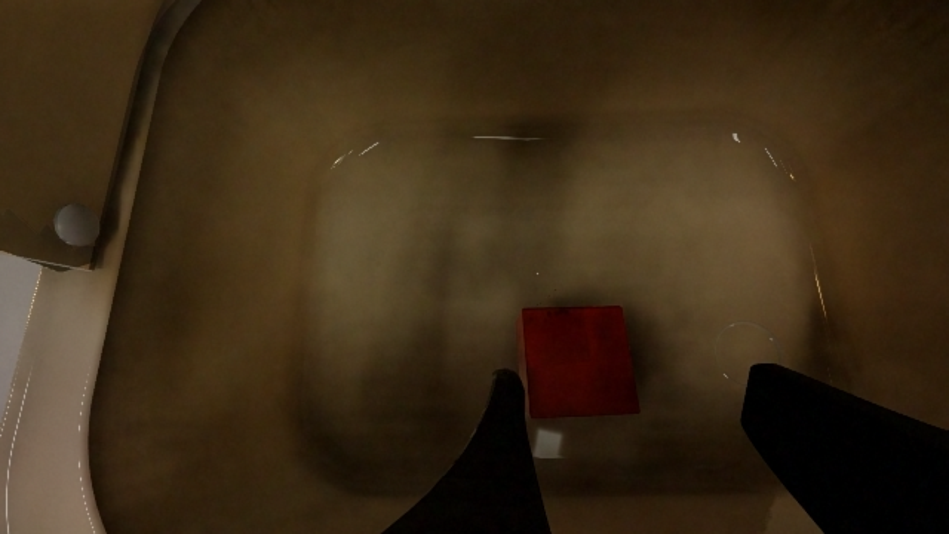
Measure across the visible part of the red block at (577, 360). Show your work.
Real span: about 5.4 cm
Edges: (519, 364), (631, 358)
Span in pixels = sqrt((631 - 519)^2 + (364 - 358)^2) = 112 px
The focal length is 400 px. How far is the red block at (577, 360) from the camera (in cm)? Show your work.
Depth = focal length * real span / span in pixels = 400 * 5.4 / 112 = 19.3 cm
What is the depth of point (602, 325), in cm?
19.0
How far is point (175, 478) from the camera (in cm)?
14.2
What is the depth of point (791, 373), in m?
0.105
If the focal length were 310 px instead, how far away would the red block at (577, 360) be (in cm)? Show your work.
Depth = focal length * real span / span in pixels = 310 * 5.4 / 112 = 14.9 cm
